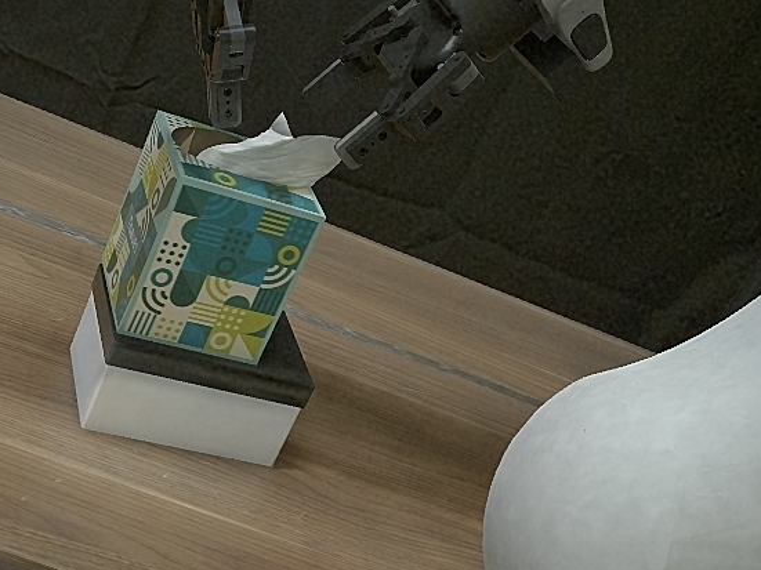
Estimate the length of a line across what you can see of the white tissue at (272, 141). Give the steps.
True size ≈ 5.1 cm
Opposite edges: (262, 180), (281, 112)
Size in pixels = √((281 − 262)² + (180 − 112)²) = 71 px
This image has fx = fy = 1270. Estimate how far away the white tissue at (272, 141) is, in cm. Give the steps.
Depth = focal length × true size ÷ size in pixels = 1270 × 5.1 ÷ 71 = 91.2 cm
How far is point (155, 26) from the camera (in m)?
1.372
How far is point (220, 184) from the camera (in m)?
0.871
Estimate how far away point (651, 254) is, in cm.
150.4
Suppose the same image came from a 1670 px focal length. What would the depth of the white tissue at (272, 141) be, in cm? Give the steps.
Depth = focal length × true size ÷ size in pixels = 1670 × 5.1 ÷ 71 = 120.0 cm
